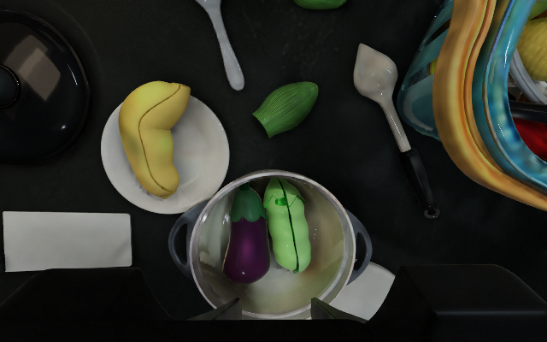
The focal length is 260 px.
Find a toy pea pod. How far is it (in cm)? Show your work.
Location: (285, 206)
Endpoints: (268, 227), (306, 222)
Span in the image = √((306 - 268)² + (227 - 222)²) = 38 px
Physical span ≈ 3.1 cm
Depth = focal length · physical span / span in the image = 260 · 3.1 / 38 = 21.2 cm
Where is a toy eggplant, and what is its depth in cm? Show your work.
Location: (255, 245)
Endpoints: (244, 284), (255, 191)
Span in the image = √((255 - 244)² + (284 - 191)²) = 94 px
Physical span ≈ 7.3 cm
Depth = focal length · physical span / span in the image = 260 · 7.3 / 94 = 20.2 cm
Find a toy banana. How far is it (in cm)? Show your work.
Location: (155, 117)
Endpoints: (144, 187), (157, 81)
Span in the image = √((157 - 144)² + (187 - 81)²) = 107 px
Physical span ≈ 7.8 cm
Depth = focal length · physical span / span in the image = 260 · 7.8 / 107 = 19.0 cm
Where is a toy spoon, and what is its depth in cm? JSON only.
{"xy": [379, 71], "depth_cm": 20.9}
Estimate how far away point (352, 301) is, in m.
0.239
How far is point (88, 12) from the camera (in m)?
0.202
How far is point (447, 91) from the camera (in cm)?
10.4
